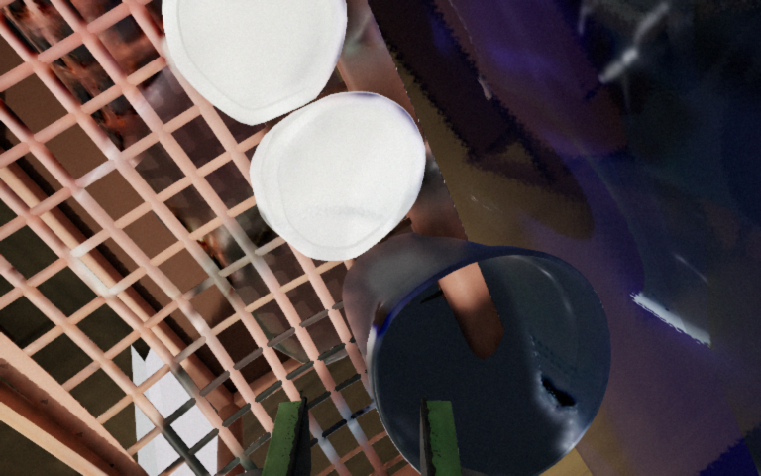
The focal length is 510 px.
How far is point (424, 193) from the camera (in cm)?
21.0
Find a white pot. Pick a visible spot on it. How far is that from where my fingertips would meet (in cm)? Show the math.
Where the fingertips would meet: at (366, 426), depth ≈ 15.2 cm
White pot: at (323, 197), depth ≈ 18.4 cm
Ahead = object depth - fingertip depth = 18.4 - 15.2 = 3.2 cm
Right of the fingertips ≈ -1.6 cm
Down from the fingertips ≈ -7.1 cm
Distance = √(ahead² + right² + down²) = √(3.2² + (-1.6)² + (-7.1)²) = 8.0 cm
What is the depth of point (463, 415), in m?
0.225
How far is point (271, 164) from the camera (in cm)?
17.3
